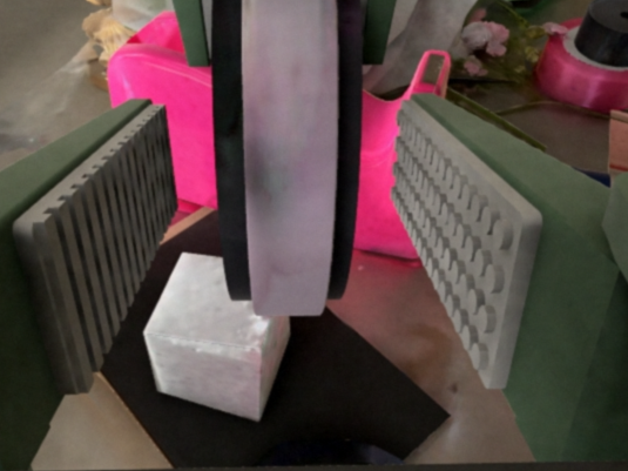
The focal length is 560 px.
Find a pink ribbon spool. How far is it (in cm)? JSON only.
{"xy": [594, 80], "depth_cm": 37.7}
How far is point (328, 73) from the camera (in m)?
0.101
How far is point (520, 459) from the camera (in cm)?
24.8
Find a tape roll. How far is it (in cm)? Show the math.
Location: (316, 38)
Edge pixels: (212, 129), (361, 129)
Span in the image = 361 − 212 = 149 px
Actual span ≈ 2.9 cm
Distance from the camera = focal length × actual span ÷ span in the image = 560 × 2.9 ÷ 149 = 10.9 cm
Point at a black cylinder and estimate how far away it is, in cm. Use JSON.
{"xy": [607, 32], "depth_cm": 36.5}
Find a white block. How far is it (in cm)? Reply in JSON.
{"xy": [193, 348], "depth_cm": 22.6}
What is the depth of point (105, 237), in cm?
7.4
